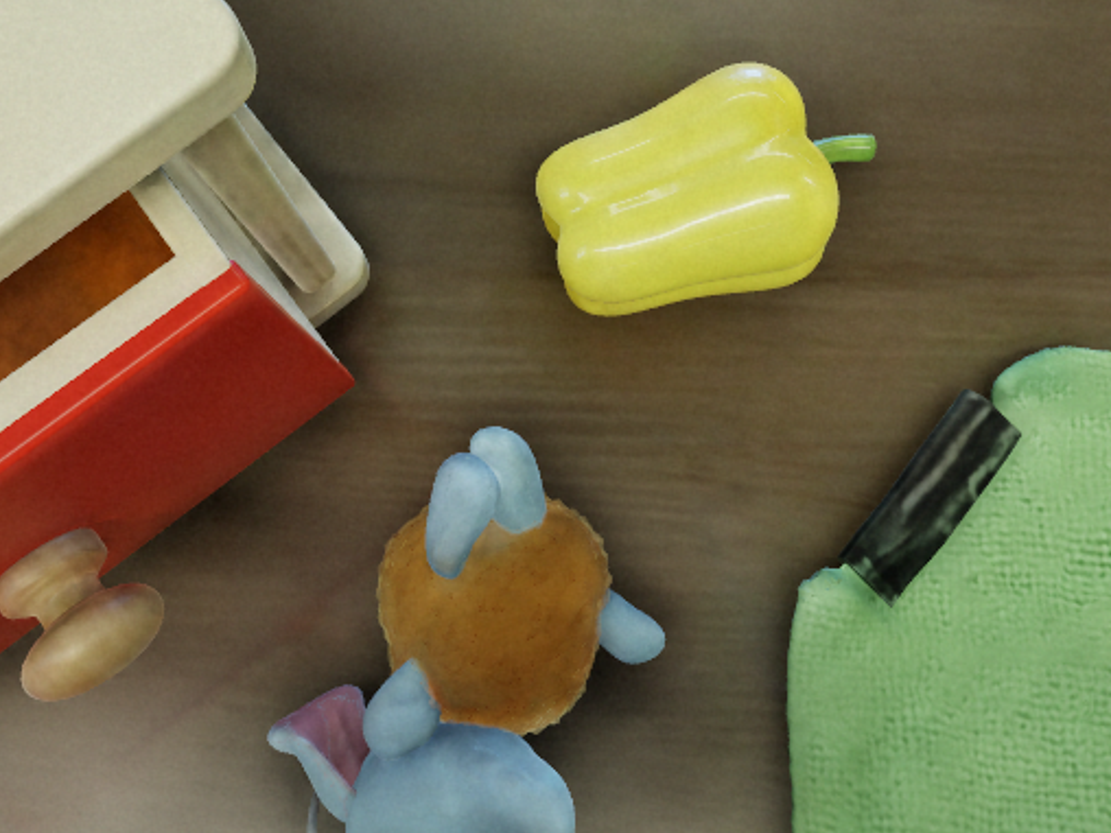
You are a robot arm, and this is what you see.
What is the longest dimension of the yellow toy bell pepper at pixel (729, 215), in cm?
A ruler laid along the yellow toy bell pepper at pixel (729, 215) would read about 7.2 centimetres.
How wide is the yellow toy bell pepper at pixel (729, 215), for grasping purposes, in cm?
Side to side, the width of the yellow toy bell pepper at pixel (729, 215) is about 4.5 centimetres.
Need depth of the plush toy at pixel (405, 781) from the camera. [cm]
From where the picture was taken, the plush toy at pixel (405, 781) is about 16.2 centimetres away.
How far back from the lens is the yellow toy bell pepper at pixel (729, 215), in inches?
The yellow toy bell pepper at pixel (729, 215) sits 6.9 inches from the camera.
